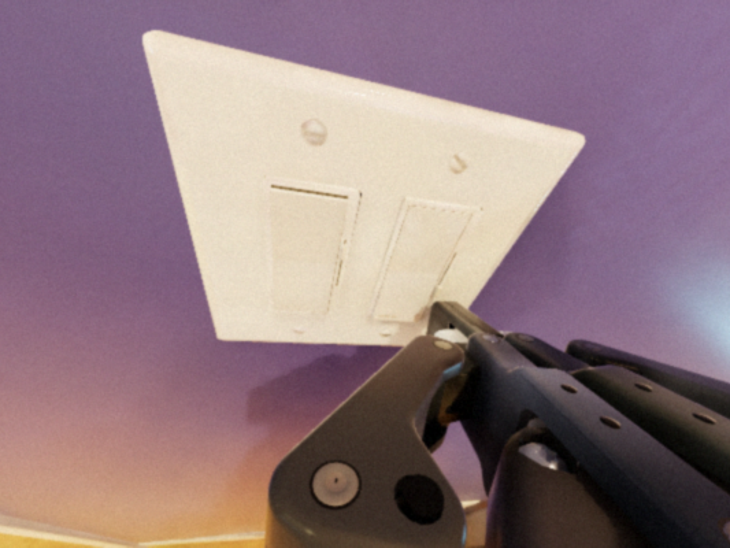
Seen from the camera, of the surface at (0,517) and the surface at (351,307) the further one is the surface at (0,517).
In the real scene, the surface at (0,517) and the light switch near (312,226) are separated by sixty-eight centimetres, point to point.
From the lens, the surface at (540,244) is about thirteen centimetres away.
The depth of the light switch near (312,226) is ten centimetres.
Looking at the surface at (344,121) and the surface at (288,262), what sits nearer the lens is the surface at (344,121).
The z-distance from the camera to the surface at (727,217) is twelve centimetres.
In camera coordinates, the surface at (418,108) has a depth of eight centimetres.
